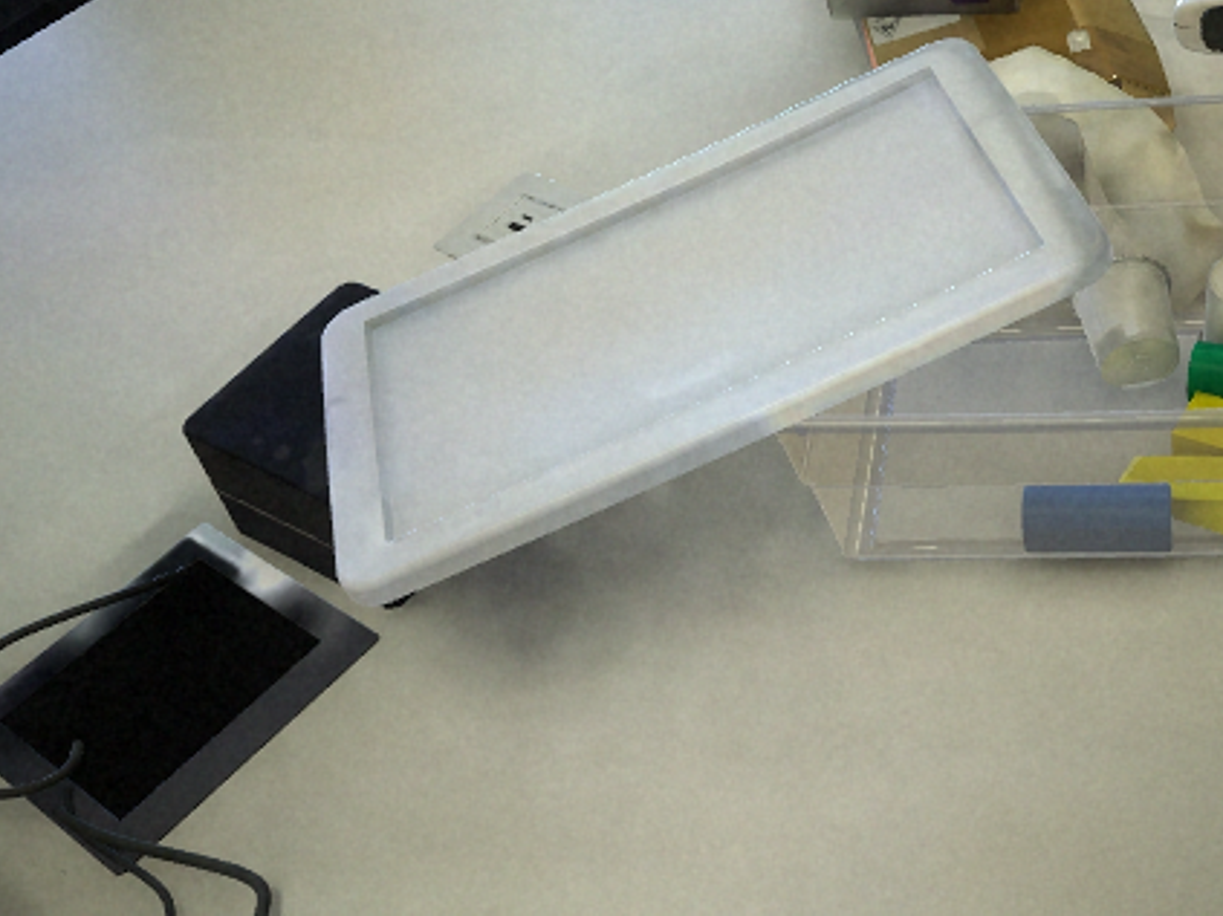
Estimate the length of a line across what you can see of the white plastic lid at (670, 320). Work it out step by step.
Physical span ≈ 33.2 cm
Edges: (330, 475), (1049, 149)
Span in the image = √((1049 - 330)² + (475 - 149)²) = 789 px
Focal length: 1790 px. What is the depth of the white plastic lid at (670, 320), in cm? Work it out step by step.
Depth = focal length × physical span / span in the image = 1790 × 33.2 / 789 = 75.3 cm
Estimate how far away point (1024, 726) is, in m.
0.716
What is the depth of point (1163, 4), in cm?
106.3
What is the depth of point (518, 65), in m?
1.138
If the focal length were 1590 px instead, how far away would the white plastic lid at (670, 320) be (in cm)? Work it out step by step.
Depth = focal length × physical span / span in the image = 1590 × 33.2 / 789 = 66.9 cm
